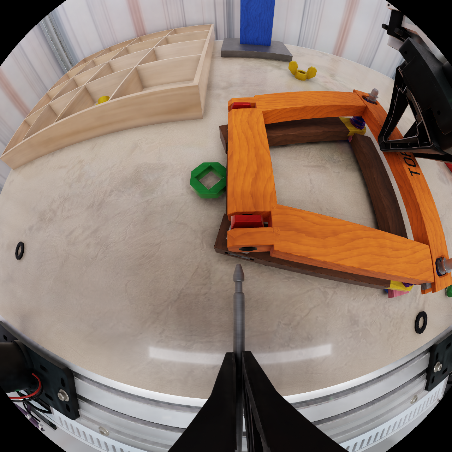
Is the fingertip distance to the bar at pixel (425, 231) shorter than 20 cm? (Y/N)

Y.

Work out how far left or right the wooden compartment box at pixel (168, 76) is from the claw. Use cm.

Left 9.9 cm.

What tool-frame translation puts the tip on the rail at pixel (385, 214)? Use cm.

Right 14.3 cm, up 6.6 cm, forward 7.0 cm.

Break down the path from the hand to the wing nut at pixel (293, 65) into its three gripper-frame parts. Use cm.

Right 11.1 cm, up 30.6 cm, forward 22.6 cm.

